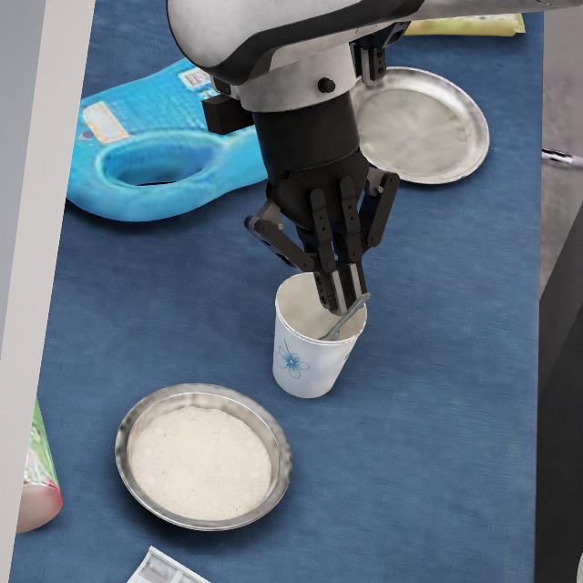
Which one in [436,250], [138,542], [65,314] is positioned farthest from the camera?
[436,250]

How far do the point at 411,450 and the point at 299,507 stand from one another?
11.3 cm

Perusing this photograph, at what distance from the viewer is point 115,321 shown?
1.841 m

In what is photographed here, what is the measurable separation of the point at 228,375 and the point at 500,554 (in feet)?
0.858

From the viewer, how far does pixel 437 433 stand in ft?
6.008

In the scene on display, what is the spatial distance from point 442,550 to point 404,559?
0.106ft

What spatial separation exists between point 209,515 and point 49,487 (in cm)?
12.9

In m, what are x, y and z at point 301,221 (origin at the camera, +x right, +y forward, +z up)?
(0.007, 1.704, 0.052)

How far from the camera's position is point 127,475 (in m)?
1.704

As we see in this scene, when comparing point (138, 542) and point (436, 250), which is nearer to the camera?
point (138, 542)

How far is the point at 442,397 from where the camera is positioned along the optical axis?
1.855 m

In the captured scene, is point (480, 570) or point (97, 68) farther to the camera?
point (97, 68)

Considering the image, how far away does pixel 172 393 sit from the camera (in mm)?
1761

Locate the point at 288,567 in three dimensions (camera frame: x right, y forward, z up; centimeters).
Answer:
(-0.2, 172.6, -21.0)

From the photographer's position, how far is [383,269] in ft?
6.329

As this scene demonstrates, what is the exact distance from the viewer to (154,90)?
6.304ft

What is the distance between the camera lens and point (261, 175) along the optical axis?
193.4 cm
